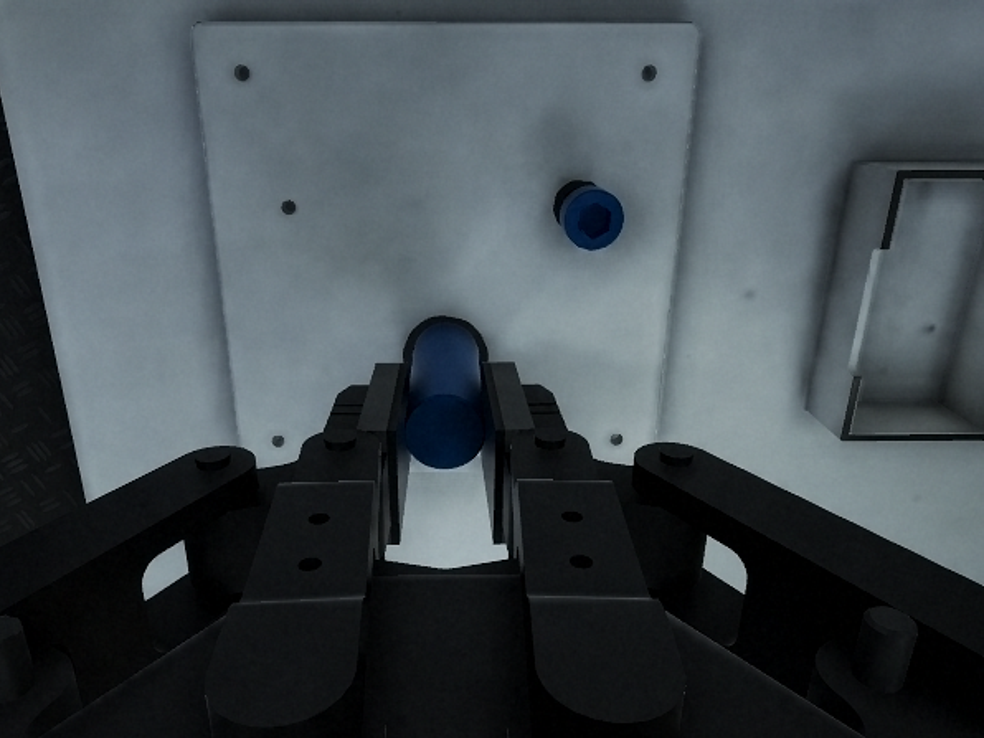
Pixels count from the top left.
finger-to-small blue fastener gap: 2 inches.
